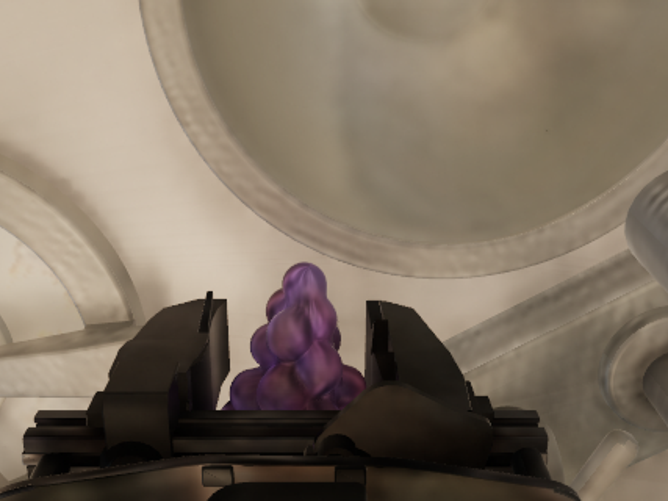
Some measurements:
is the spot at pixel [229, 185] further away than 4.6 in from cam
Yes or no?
yes
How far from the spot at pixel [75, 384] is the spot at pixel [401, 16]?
around 5.9 in
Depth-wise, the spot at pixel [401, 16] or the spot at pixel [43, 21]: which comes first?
the spot at pixel [43, 21]
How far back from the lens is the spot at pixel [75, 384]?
around 8.5 in
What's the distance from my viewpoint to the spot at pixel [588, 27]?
around 9.8 in
